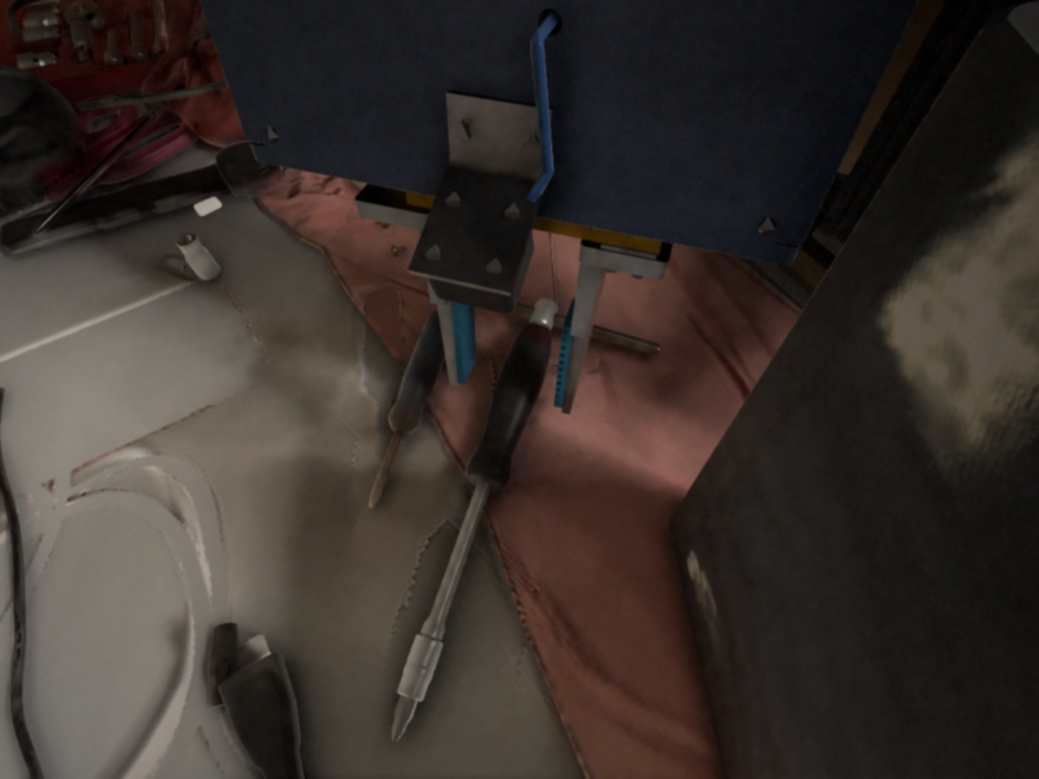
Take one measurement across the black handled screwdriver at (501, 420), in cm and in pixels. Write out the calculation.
Actual size ≈ 15.7 cm
Opposite edges: (427, 636), (544, 298)
Size in pixels = √((544 - 427)² + (636 - 298)²) = 358 px
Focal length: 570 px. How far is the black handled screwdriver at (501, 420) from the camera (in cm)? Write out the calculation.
Depth = focal length · actual size / size in pixels = 570 · 15.7 / 358 = 25.0 cm
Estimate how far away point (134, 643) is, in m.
0.222
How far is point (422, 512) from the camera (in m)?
0.247
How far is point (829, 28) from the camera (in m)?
0.111
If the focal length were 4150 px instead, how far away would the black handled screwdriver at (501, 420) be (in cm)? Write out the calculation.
Depth = focal length · actual size / size in pixels = 4150 · 15.7 / 358 = 182.0 cm
